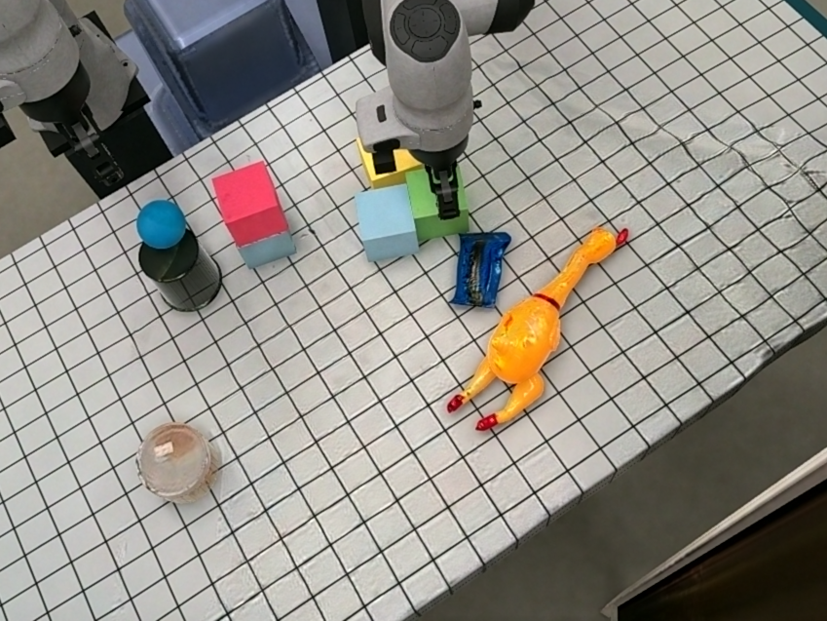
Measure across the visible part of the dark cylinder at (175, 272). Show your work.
True size ~ 8.0 cm
Edge pixels: (155, 287), (206, 251)
Apparent size = sqrt((206 - 155)**2 + (287 - 251)**2) = 62 px
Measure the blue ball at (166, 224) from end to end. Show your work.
True size ~ 6.2 cm
Edge pixels: (136, 224), (186, 224)
Apparent size = 186 - 136 = 50 px
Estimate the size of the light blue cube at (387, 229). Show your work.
True size ~ 9.7 cm
Edge pixels: (379, 189), (393, 258)
Apparent size = sqrt((393 - 379)**2 + (258 - 189)**2) = 70 px
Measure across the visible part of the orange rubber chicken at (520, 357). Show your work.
True size ~ 30.6 cm
Edge pixels: (475, 429), (601, 228)
Apparent size = sqrt((601 - 475)**2 + (429 - 228)**2) = 237 px
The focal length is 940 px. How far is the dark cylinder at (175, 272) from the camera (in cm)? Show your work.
Depth = focal length * true size / apparent size = 940 * 8.0 / 62 = 121.3 cm
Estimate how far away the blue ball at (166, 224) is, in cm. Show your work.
Depth = focal length * true size / apparent size = 940 * 6.2 / 50 = 116.6 cm
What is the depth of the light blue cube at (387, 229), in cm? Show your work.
Depth = focal length * true size / apparent size = 940 * 9.7 / 70 = 130.3 cm
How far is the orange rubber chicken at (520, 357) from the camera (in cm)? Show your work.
Depth = focal length * true size / apparent size = 940 * 30.6 / 237 = 121.4 cm
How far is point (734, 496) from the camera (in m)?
1.752
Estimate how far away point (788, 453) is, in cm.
176.9
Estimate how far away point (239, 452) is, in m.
1.186
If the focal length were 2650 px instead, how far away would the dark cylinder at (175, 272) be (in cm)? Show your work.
Depth = focal length * true size / apparent size = 2650 * 8.0 / 62 = 341.9 cm
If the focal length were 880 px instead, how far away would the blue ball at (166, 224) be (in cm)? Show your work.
Depth = focal length * true size / apparent size = 880 * 6.2 / 50 = 109.1 cm
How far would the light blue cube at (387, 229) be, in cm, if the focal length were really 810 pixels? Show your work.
Depth = focal length * true size / apparent size = 810 * 9.7 / 70 = 112.2 cm
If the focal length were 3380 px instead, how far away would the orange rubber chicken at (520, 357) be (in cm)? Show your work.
Depth = focal length * true size / apparent size = 3380 * 30.6 / 237 = 436.4 cm
